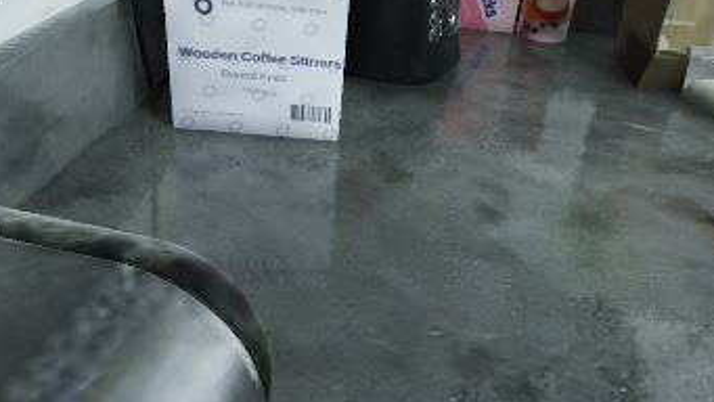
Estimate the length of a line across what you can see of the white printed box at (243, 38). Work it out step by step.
True span ≈ 14.2 cm
Endpoints: (167, 32), (344, 47)
Span in the image = √((344 − 167)² + (47 − 32)²) = 178 px
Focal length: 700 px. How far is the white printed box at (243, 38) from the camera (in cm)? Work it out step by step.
Depth = focal length × true span / span in the image = 700 × 14.2 / 178 = 55.8 cm
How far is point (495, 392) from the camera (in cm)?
39.7
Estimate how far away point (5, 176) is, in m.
0.464
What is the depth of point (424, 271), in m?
0.483
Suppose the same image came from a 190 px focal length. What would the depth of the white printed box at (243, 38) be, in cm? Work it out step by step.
Depth = focal length × true span / span in the image = 190 × 14.2 / 178 = 15.2 cm
